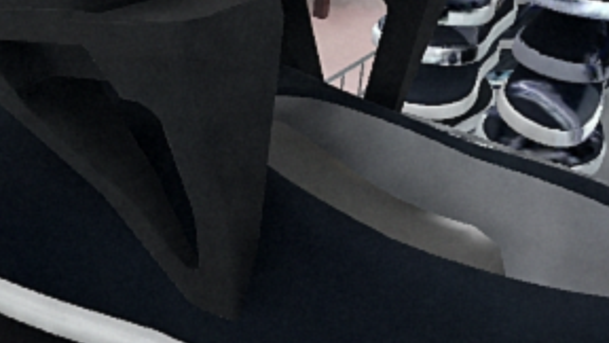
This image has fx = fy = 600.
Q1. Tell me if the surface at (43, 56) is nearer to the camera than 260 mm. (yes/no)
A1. Yes

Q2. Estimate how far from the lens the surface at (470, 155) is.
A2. About 144 mm

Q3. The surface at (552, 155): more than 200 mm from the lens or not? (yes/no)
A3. Yes

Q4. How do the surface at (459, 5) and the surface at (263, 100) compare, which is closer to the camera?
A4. The surface at (263, 100)

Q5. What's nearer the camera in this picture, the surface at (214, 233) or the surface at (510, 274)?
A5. The surface at (214, 233)

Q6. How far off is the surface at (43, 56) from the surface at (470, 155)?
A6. About 94 mm

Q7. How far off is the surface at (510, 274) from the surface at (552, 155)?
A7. About 371 mm

